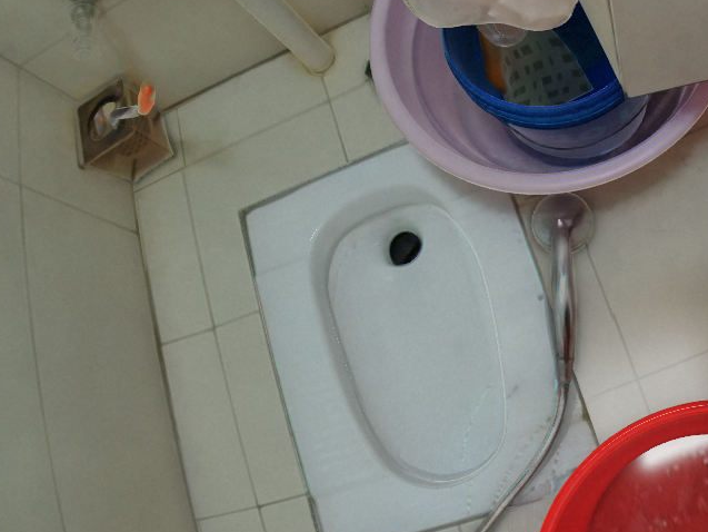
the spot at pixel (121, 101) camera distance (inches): 47
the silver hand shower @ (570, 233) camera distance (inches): 38
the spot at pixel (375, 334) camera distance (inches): 49
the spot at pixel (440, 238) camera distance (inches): 48
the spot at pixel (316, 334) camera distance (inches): 45
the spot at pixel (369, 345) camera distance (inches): 48
